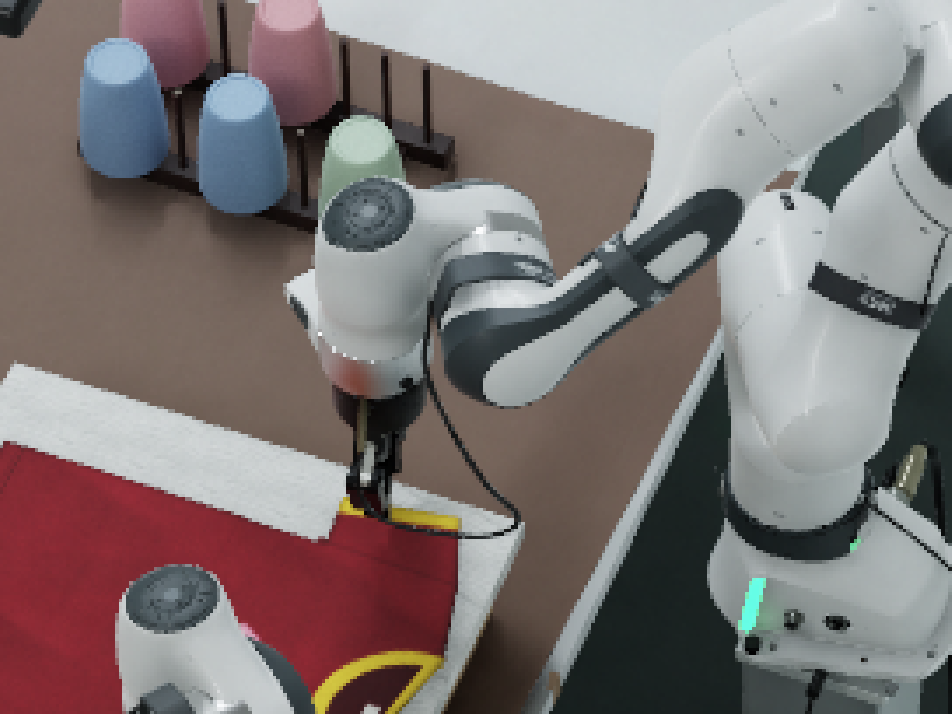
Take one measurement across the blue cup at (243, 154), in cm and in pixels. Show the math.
Real size ~ 12.3 cm
Edge pixels: (243, 74), (243, 213)
Size in the image = 213 - 74 = 139 px
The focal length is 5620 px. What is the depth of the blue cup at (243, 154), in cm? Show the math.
Depth = focal length * real size / size in the image = 5620 * 12.3 / 139 = 497.3 cm
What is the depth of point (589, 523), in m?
4.692
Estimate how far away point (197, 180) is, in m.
4.854
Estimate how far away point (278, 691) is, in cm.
404.3
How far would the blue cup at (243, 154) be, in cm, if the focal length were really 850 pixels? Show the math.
Depth = focal length * real size / size in the image = 850 * 12.3 / 139 = 75.2 cm
